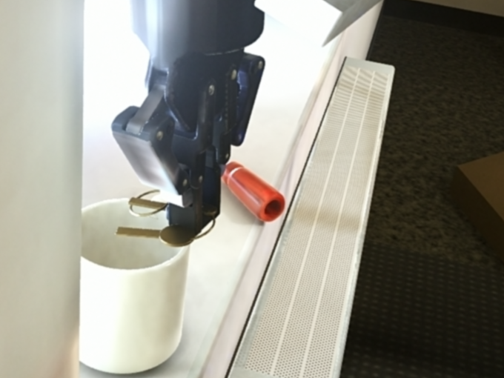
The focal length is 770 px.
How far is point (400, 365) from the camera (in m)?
1.729
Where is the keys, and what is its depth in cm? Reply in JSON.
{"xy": [187, 235], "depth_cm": 47.2}
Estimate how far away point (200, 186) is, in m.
0.457
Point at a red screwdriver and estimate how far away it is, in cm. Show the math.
Position in the image: (273, 207)
Edges: (241, 201), (263, 180)
Apparent size = sqrt((263 - 241)^2 + (201 - 180)^2) = 30 px
Physical size: about 3.1 cm
Depth = focal length * physical size / apparent size = 770 * 3.1 / 30 = 79.6 cm
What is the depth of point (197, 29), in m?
0.390
